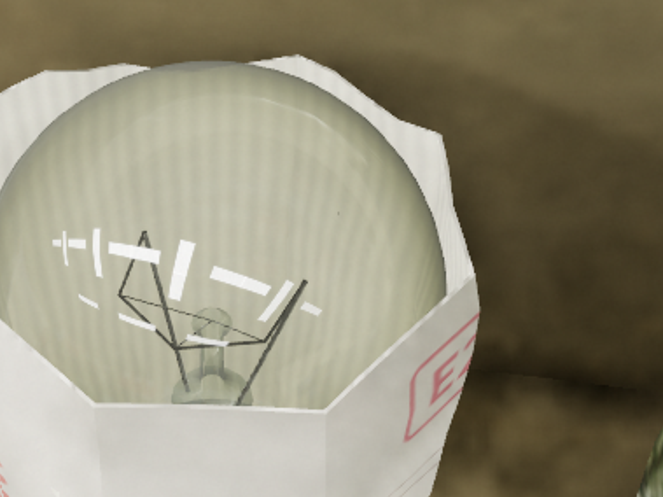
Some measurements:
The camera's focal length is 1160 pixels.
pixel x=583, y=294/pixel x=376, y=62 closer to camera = pixel x=376, y=62
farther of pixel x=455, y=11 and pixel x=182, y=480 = pixel x=455, y=11
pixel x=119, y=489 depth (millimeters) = 100
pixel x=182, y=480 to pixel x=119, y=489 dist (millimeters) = 6
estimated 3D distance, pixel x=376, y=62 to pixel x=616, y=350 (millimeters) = 69
